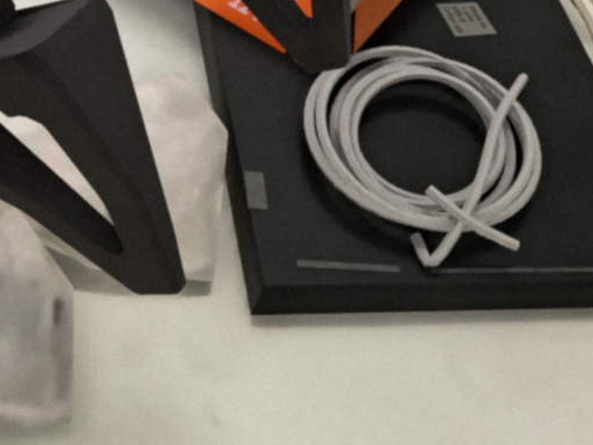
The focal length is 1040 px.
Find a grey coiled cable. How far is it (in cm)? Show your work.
Pixel: (404, 62)
Opposite edges: (305, 130), (536, 183)
Size in pixels = sqrt((536 - 305)**2 + (183 - 130)**2) = 237 px
Actual size ~ 10.3 cm
Depth = focal length * actual size / size in pixels = 1040 * 10.3 / 237 = 45.2 cm
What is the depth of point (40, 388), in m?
0.35
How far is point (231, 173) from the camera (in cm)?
43.7
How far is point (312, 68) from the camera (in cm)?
29.8
